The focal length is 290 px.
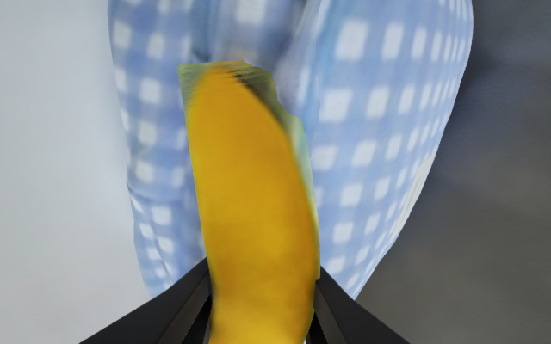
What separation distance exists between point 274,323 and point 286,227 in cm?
3.4

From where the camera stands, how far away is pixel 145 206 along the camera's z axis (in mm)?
152

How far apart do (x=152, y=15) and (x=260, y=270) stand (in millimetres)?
116

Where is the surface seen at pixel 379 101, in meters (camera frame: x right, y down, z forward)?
(0.036, -0.025, 0.103)

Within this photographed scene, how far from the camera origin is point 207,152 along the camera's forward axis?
9.0 centimetres

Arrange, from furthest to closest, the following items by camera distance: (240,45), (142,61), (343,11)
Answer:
(142,61), (240,45), (343,11)

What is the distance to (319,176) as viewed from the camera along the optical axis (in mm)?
110

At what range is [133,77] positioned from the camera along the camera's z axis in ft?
0.435

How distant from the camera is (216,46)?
0.107 m

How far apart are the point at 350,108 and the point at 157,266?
0.516ft

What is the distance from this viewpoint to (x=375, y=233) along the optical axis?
14.9 centimetres

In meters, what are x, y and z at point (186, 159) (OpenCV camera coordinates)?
(-0.043, -0.006, 0.140)

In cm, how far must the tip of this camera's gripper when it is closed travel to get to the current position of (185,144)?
6.7

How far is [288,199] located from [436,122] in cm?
11.6

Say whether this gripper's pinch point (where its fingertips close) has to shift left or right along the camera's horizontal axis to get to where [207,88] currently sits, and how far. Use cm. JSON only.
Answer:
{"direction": "left", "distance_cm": 1.8}

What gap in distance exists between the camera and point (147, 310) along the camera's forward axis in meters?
0.067

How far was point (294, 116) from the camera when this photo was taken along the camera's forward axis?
0.305ft

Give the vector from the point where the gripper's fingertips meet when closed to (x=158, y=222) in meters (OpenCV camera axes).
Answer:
(-0.056, -0.011, 0.041)

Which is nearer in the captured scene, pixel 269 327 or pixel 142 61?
pixel 269 327

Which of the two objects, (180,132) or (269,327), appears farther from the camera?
(180,132)

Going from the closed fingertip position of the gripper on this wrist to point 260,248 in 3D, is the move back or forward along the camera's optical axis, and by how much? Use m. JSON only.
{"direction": "back", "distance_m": 0.030}

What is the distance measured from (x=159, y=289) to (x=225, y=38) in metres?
0.177

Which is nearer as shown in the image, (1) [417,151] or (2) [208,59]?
(2) [208,59]

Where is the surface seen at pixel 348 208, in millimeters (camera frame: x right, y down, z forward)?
(31, 16, 126)

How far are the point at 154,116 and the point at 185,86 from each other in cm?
4.3

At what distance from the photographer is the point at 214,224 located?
8.2 cm

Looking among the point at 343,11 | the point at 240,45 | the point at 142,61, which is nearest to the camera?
the point at 343,11
